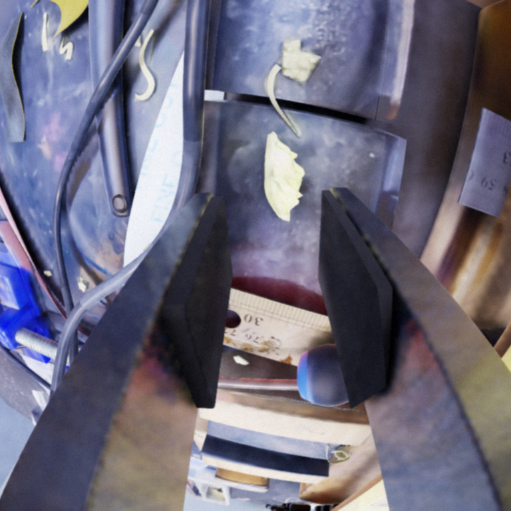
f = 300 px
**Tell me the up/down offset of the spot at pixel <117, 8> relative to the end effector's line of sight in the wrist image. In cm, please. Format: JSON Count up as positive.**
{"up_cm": 8.2}

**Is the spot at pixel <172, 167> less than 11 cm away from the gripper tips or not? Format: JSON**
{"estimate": true}

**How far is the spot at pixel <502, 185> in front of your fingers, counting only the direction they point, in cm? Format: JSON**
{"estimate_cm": 0.6}

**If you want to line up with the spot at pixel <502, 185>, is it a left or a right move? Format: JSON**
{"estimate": "right"}

